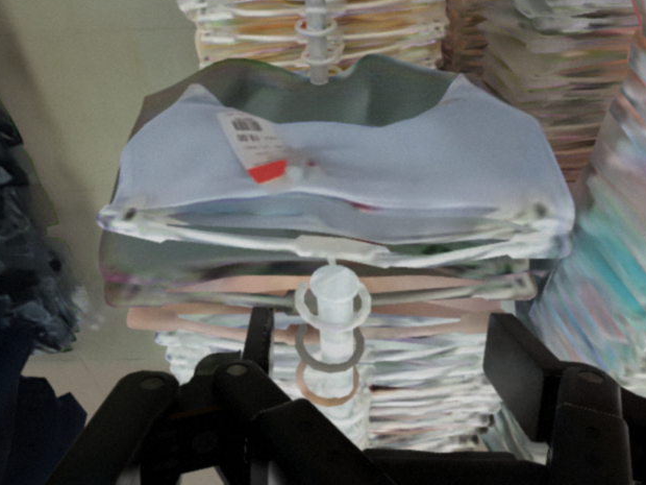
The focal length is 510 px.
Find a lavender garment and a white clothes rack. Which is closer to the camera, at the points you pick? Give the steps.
Lavender garment: at (358, 186), depth ≈ 34.1 cm
White clothes rack: at (334, 285), depth ≈ 26.2 cm
Comparison: 26.2 < 34.1
Closer to the camera: white clothes rack
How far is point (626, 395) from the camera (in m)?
0.12
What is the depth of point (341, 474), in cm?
8.1
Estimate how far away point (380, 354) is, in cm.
39.0
